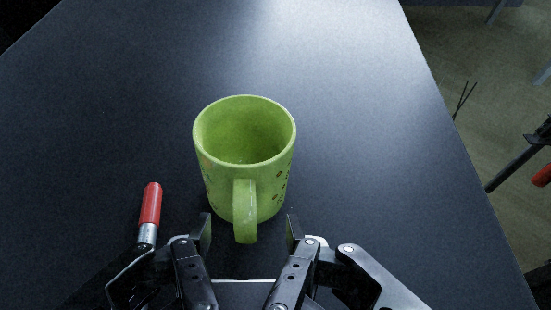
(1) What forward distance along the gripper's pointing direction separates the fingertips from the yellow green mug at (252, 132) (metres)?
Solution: approximately 0.113 m
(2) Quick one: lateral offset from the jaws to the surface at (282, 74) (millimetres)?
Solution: right: 48 mm
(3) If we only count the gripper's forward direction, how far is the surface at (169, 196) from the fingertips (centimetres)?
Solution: approximately 11.1 cm
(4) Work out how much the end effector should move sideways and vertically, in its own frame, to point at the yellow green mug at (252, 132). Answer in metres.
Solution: right: 0.002 m, then up: 0.049 m
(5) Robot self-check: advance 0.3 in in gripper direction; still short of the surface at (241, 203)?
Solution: yes
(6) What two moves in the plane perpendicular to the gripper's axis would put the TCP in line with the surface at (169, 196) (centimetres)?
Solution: left: 8.8 cm, then down: 2.0 cm
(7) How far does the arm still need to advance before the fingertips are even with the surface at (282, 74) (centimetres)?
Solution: approximately 29.3 cm
